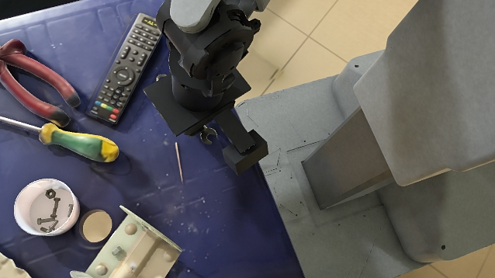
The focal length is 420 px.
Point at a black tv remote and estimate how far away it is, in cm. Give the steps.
Pixel: (114, 102)
Endpoints: (101, 118), (153, 17)
Apparent size = √((153 − 101)² + (118 − 17)²) = 114 px
True size ≈ 16.6 cm
Distance = focal length × true size ÷ apparent size = 420 × 16.6 ÷ 114 = 61.2 cm
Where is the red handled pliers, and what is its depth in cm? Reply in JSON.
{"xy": [1, 56], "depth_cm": 56.4}
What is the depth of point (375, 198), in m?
0.990
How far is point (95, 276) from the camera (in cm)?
45.4
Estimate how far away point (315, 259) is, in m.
0.927
